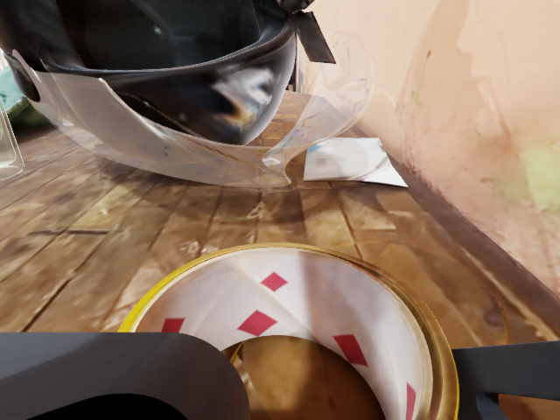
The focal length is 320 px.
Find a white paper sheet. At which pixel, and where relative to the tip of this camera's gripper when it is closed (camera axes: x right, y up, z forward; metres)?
(370, 164), offset (0.102, 0.099, 0.262)

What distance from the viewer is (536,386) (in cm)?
6.2

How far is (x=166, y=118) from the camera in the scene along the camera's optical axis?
0.763 feet

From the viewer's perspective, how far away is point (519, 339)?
0.475 ft

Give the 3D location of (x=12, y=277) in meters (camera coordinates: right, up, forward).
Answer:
(-0.156, -0.040, 0.185)

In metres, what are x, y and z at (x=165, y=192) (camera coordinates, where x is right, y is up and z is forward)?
(-0.107, 0.017, 0.296)

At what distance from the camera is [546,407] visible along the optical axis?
11.8 cm

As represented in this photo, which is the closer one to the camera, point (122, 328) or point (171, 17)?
point (122, 328)

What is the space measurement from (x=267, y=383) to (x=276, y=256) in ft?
0.17

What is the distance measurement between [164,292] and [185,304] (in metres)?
0.01

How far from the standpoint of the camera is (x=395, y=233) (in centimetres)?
22.9

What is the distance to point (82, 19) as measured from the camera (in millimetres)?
332

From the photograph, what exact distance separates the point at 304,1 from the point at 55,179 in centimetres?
29.5

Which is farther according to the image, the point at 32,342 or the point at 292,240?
the point at 292,240

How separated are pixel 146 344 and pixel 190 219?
0.775ft

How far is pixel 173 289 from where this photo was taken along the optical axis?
0.11 meters

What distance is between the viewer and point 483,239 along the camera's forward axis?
0.22 meters

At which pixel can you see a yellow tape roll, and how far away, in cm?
(421, 379), 7.8 cm
